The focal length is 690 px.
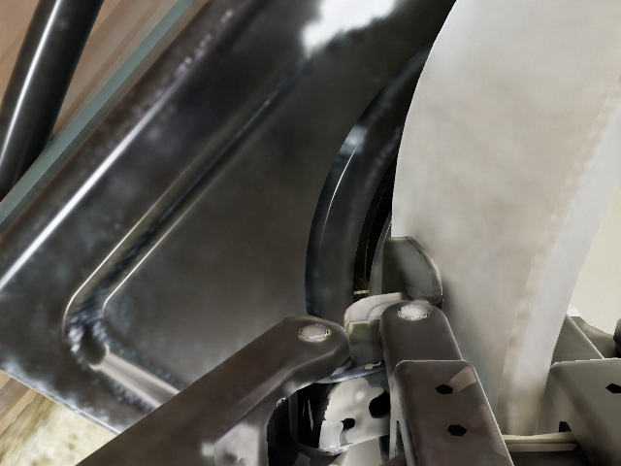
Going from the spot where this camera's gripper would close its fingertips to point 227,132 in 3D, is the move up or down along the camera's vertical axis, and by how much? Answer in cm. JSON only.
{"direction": "up", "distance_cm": 3.8}

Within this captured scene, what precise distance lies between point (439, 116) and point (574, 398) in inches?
3.11

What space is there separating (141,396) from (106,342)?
21 millimetres

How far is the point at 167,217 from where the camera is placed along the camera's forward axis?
0.683 ft

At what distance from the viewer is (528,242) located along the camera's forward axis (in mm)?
103

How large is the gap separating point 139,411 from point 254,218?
0.239ft

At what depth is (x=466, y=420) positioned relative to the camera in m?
0.088

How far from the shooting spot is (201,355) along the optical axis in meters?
0.231

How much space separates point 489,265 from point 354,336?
0.028m

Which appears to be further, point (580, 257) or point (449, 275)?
point (449, 275)

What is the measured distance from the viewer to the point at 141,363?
0.227 metres

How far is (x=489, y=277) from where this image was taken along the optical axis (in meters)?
0.115

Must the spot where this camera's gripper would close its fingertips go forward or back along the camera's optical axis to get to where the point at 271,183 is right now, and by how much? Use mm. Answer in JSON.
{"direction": "forward", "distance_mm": 45}

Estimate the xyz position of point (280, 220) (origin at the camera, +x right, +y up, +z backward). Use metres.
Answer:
(-0.009, 0.004, -0.220)

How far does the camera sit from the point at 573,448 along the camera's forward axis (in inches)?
3.62

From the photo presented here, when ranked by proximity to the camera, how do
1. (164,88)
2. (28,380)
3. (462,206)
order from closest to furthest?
(462,206)
(164,88)
(28,380)

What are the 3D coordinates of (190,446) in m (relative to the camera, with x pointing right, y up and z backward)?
(-0.016, -0.028, -0.091)

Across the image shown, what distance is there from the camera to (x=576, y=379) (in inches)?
3.80

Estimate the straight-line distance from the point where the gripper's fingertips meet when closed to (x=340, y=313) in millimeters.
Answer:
66

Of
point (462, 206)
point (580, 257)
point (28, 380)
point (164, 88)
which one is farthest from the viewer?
point (28, 380)

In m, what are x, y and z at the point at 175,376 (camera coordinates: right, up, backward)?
(-0.046, -0.048, -0.232)

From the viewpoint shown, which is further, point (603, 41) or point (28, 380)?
point (28, 380)

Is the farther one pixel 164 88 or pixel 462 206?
pixel 164 88

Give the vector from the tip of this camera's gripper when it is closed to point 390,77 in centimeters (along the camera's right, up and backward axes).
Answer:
(-0.4, 5.7, -4.1)

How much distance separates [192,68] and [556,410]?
131 millimetres

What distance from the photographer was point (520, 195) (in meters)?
0.109

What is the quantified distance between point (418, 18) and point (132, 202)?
100 mm
